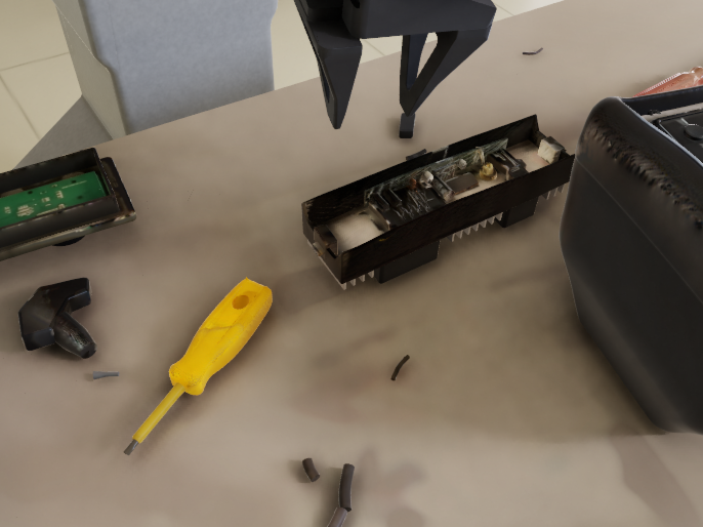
Input: Along the viewing direction, how far away is the yellow screwdriver located at [221, 340]?
A: 36.9 cm B: 114.3 cm C: 65.0 cm
Output: A
Input: is the black connector located at [53, 300] nearer to camera compared to the dark insulation scraps located at [345, 475]
A: No B: Yes
Output: A
Input: Less than 88 cm from the camera: is that where the spot at pixel [389, 40] is?
A: No B: Yes
Output: A
Input: How far into the scene is the spot at pixel [141, 502], counting from the camera?
A: 68.5 cm B: 33.0 cm C: 15.9 cm
Output: B
Input: Determine whether the spot at pixel [328, 330] is positioned farther from the camera than the spot at pixel [552, 205].
A: No B: Yes
Output: A
Input: How far away from the viewer does the spot at pixel [644, 322] sit?
A: 17.5 cm B: 32.9 cm C: 62.2 cm D: 117.3 cm
Output: B
